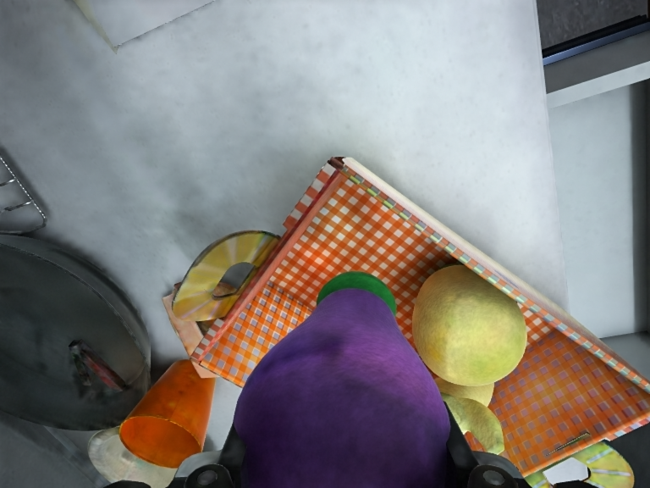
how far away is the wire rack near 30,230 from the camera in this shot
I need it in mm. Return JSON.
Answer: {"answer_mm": 363}
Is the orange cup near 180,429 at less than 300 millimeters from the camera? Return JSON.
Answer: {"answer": false}
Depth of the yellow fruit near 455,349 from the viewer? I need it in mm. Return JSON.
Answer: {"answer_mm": 258}
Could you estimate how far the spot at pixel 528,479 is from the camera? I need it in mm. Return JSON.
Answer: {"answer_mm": 321}
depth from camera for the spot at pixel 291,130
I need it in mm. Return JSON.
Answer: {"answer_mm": 303}
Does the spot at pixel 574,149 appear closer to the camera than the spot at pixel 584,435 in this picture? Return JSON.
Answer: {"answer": false}
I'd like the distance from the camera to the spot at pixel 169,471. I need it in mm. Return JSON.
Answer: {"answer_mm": 545}
